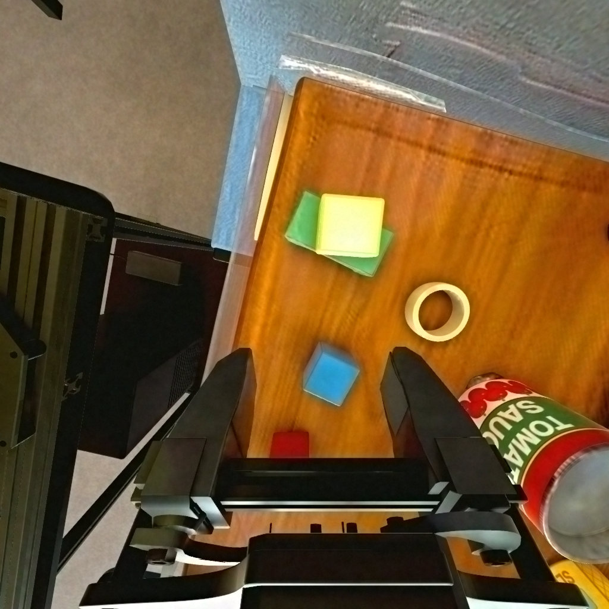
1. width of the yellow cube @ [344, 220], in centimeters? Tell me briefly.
Maybe 3.2 cm.
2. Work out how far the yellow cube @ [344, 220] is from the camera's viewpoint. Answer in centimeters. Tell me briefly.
Its depth is about 12.8 cm.
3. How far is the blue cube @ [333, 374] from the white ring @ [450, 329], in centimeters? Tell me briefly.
Straight line: 9.2 cm.
